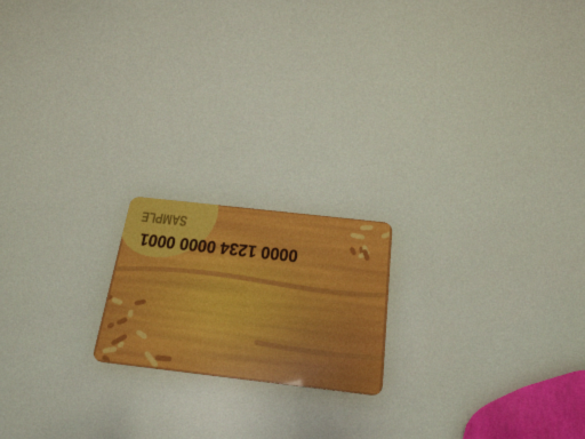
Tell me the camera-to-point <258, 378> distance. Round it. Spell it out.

seventeen centimetres

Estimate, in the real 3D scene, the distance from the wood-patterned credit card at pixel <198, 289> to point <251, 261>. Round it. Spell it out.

two centimetres

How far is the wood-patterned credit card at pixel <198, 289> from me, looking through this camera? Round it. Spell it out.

eighteen centimetres

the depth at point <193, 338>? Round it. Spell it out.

eighteen centimetres

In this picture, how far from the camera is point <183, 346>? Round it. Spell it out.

eighteen centimetres

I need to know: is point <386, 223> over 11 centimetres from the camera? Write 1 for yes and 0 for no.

1

